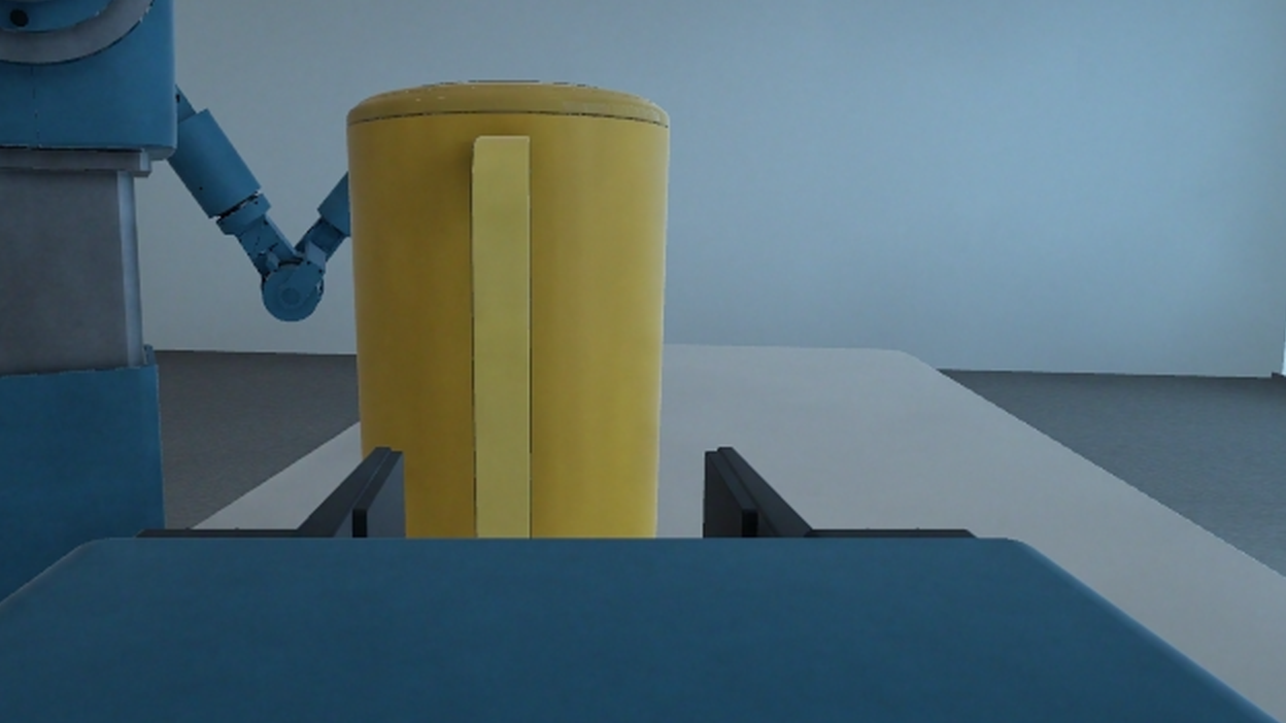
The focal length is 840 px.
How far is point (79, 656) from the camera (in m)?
0.09
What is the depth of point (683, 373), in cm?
116.1
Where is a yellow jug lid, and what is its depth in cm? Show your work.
Pixel: (485, 91)
Endpoints: (358, 103), (656, 105)
Size in the image = √((656 − 358)² + (105 − 103)²) = 298 px
Actual size ≈ 12.3 cm
Distance = focal length × actual size / size in the image = 840 × 12.3 / 298 = 34.7 cm
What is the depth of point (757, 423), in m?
0.88
